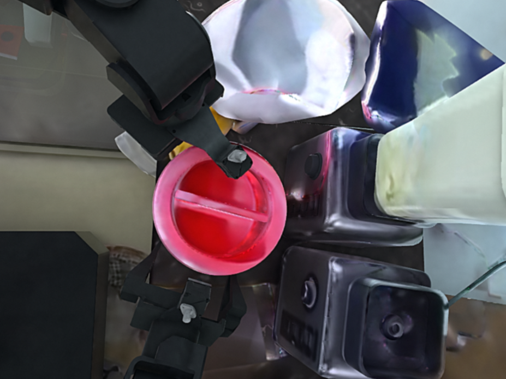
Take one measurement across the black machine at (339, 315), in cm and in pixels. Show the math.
True span ≈ 28.5 cm
Edges: (276, 306), (446, 331)
Span in pixels = √((446 − 276)² + (331 − 306)²) = 172 px
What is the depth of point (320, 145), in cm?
59.5
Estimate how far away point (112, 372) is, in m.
1.155
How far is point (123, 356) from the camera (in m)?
1.169
